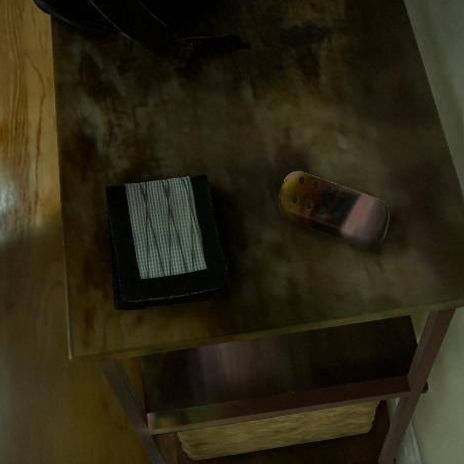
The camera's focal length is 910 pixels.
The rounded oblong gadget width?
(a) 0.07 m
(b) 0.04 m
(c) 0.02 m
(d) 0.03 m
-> b
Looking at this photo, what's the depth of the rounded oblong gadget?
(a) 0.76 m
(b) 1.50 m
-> a
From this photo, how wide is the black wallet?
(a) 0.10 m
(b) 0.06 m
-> a
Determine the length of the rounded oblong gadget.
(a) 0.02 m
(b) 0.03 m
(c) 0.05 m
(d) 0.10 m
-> d
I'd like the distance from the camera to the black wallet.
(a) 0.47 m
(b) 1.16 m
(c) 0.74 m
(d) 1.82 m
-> c
